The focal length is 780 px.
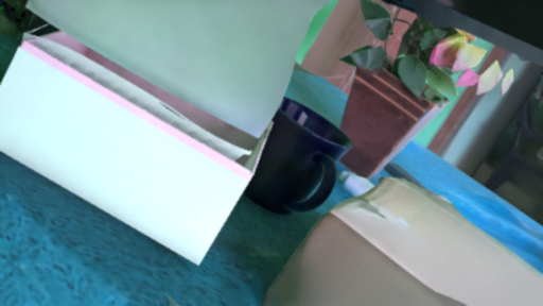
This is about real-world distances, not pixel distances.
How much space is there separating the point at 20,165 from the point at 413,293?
1.007ft

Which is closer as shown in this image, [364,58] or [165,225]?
[165,225]

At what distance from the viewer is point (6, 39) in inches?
32.74

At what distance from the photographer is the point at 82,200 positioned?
595 mm

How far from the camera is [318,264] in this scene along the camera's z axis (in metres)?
0.573

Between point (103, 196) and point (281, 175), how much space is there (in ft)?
0.746

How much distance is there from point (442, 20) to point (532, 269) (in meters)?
0.294

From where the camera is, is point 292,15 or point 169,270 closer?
point 292,15

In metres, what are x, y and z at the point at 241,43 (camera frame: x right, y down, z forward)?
(-0.021, -0.076, 0.539)

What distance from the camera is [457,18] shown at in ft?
1.408

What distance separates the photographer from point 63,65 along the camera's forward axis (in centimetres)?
57.4

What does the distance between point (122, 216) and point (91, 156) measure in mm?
52

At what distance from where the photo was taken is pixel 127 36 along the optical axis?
55.0 centimetres

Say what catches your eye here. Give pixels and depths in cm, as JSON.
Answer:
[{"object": "flower planter", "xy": [387, 85], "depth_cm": 106.3}]

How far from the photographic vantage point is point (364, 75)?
1079mm

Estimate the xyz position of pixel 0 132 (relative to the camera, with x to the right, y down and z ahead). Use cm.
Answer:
(-20.6, -1.6, 59.1)

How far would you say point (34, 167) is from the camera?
596mm

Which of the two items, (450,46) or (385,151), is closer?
(450,46)
